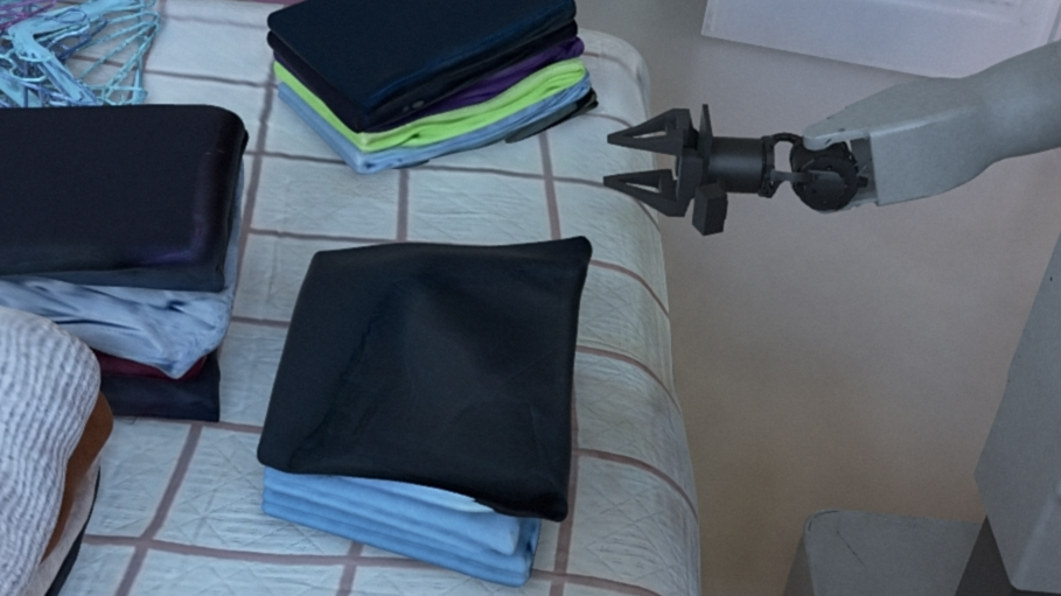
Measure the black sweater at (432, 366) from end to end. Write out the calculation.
Real size ≈ 25.4 cm
Edges: (282, 352), (572, 379)
Apparent size = √((572 - 282)² + (379 - 352)²) = 291 px
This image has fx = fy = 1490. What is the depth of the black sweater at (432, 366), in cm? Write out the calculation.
Distance from the camera = focal length × real size / apparent size = 1490 × 25.4 / 291 = 130.1 cm
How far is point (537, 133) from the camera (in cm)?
187.9
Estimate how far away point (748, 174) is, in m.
1.492
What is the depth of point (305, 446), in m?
1.223
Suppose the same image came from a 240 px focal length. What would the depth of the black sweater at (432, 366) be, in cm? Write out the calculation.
Distance from the camera = focal length × real size / apparent size = 240 × 25.4 / 291 = 20.9 cm
